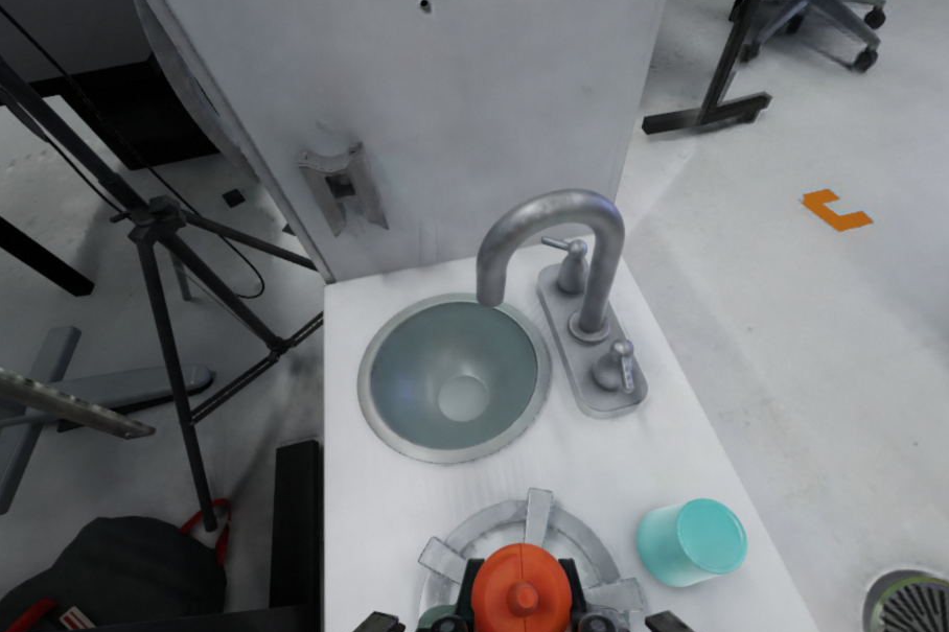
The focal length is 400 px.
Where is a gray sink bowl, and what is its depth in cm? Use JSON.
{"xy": [475, 364], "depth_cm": 41.6}
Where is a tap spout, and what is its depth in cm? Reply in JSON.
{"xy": [528, 214], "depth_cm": 21.8}
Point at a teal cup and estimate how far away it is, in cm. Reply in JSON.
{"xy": [695, 535], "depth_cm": 22.0}
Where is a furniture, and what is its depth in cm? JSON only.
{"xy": [746, 56], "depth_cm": 150.8}
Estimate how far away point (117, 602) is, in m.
0.586
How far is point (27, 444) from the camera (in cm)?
76.0
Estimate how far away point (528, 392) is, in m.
0.362
